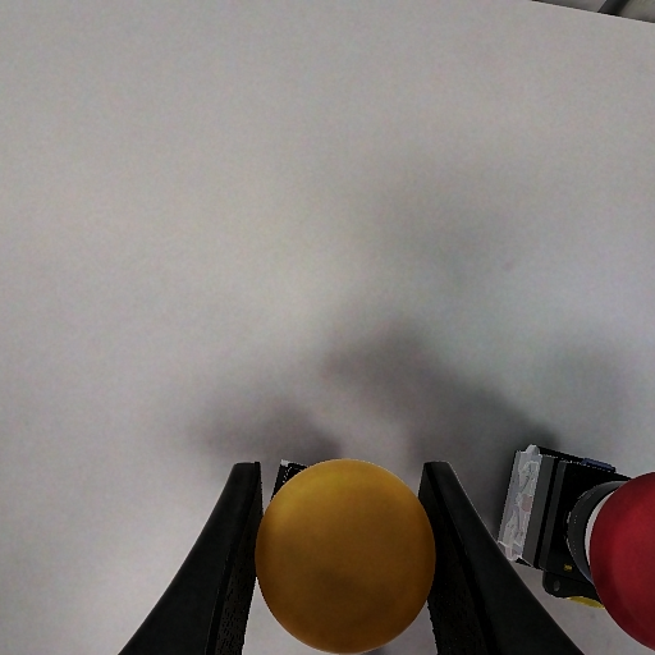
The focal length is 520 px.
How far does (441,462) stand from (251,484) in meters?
0.04

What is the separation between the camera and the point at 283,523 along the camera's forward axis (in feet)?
0.35

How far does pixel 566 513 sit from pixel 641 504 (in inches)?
1.46

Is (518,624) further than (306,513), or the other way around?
(306,513)

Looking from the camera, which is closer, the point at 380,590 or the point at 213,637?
the point at 213,637

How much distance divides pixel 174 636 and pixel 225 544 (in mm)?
19

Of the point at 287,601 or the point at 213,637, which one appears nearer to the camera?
the point at 213,637

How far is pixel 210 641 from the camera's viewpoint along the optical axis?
3.24 inches

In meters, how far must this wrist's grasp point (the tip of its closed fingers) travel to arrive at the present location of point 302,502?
0.02

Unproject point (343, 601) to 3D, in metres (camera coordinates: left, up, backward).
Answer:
(-0.003, -0.054, -0.103)

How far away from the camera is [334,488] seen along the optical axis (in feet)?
0.36

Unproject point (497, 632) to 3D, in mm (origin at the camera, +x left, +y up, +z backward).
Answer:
(-27, -49, -83)

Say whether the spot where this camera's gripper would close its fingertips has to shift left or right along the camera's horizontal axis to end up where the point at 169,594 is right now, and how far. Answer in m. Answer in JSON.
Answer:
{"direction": "left", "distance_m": 0.031}

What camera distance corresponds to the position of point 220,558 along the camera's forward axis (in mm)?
97

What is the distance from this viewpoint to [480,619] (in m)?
0.09

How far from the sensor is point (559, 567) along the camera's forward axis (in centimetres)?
14.5

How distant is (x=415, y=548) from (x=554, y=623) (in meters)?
0.03

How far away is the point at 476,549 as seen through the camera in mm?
98

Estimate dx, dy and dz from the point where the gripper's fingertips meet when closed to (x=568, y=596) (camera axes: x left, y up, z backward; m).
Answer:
(-0.062, -0.036, -0.017)

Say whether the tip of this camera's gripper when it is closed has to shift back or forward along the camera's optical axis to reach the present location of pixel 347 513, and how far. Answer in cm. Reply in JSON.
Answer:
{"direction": "back", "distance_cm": 1.9}

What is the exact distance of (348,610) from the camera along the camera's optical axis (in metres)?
0.10

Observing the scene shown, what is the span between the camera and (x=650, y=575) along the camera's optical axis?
0.357 feet

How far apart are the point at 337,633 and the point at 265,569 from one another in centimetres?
1.8

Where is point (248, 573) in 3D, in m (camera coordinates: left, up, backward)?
(0.017, -0.053, -0.113)
